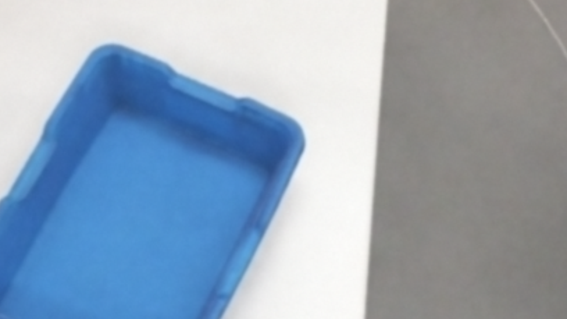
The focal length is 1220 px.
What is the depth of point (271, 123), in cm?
121.9
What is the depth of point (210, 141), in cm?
128.7
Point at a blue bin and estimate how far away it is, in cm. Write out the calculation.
Position in the image: (103, 173)
Edges: (25, 164), (244, 274)
Apparent span = sqrt((244 - 25)**2 + (274 - 164)**2) = 245 px
Real span ~ 24.2 cm
Depth = focal length * real span / apparent span = 1220 * 24.2 / 245 = 120.5 cm
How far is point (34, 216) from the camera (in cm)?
122.5
